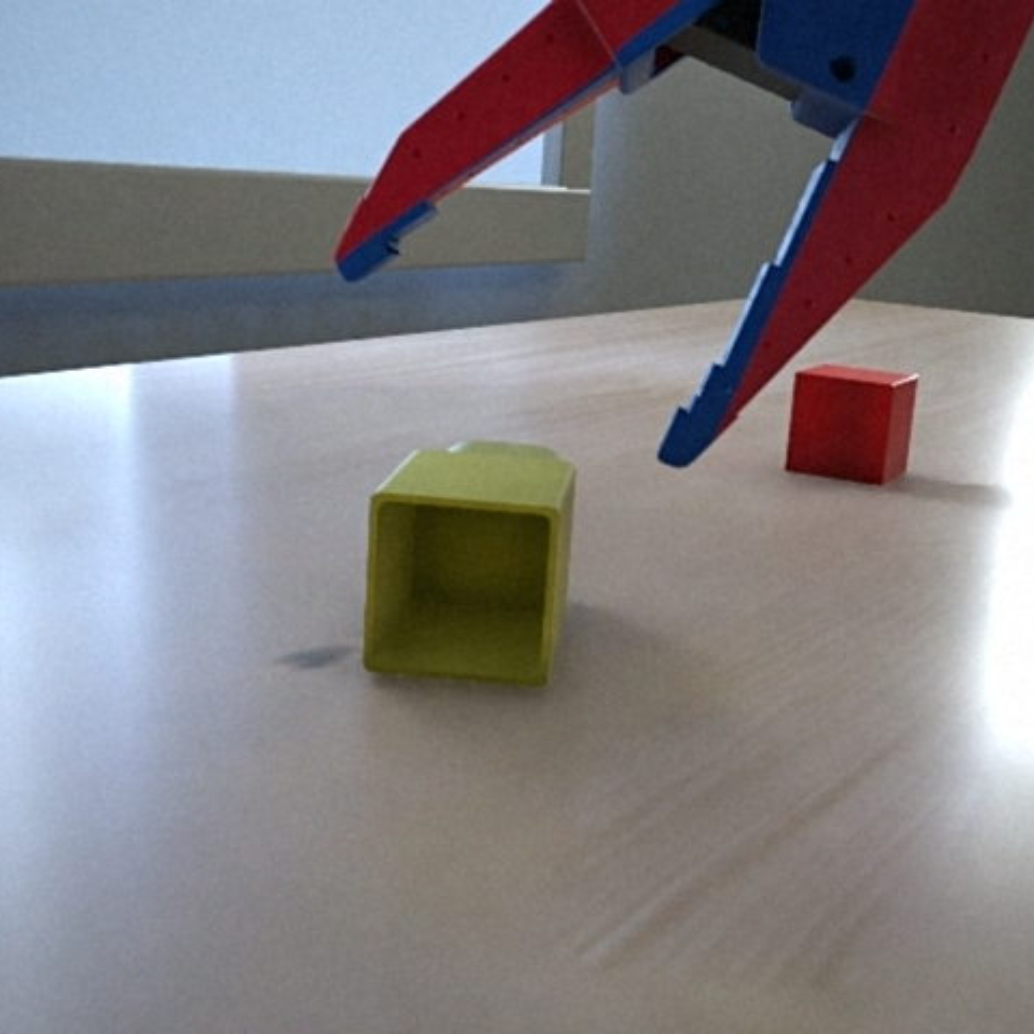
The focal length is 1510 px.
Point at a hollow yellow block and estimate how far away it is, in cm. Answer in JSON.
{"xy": [429, 608], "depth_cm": 28.5}
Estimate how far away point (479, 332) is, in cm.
76.2
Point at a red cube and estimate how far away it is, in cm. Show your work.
Pixel: (862, 429)
Opposite edges: (843, 480), (857, 368)
Apparent span = √((857 − 843)² + (480 − 368)²) = 113 px
Actual span ≈ 3.5 cm
Depth = focal length × actual span ÷ apparent span = 1510 × 3.5 ÷ 113 = 46.8 cm
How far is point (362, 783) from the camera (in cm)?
20.9
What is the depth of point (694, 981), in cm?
16.5
